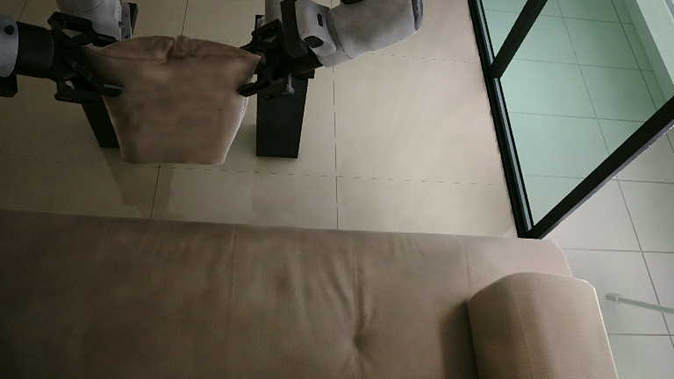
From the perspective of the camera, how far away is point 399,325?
113.2 cm

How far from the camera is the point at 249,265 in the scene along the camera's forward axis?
116.2 centimetres

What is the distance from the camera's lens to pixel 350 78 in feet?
6.555

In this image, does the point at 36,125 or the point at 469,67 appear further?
the point at 469,67

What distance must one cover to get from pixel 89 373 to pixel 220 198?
2.456ft

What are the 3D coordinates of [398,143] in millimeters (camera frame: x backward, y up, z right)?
(-1878, 165, 222)

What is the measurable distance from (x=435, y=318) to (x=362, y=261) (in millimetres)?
204

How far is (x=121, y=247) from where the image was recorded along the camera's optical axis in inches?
45.04

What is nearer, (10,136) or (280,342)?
(280,342)

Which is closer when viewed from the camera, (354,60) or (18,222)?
(18,222)

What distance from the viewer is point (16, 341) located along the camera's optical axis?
101.1 centimetres

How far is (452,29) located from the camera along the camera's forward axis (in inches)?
87.21

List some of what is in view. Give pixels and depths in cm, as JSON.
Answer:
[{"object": "beige pillow", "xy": [160, 75], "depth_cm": 86.1}]

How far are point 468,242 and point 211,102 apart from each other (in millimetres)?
717

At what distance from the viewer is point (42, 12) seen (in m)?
1.944

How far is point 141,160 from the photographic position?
123.8 cm

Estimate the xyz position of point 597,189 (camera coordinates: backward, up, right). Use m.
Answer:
(-1.403, -0.001, 0.697)

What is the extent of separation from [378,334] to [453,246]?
0.300 meters
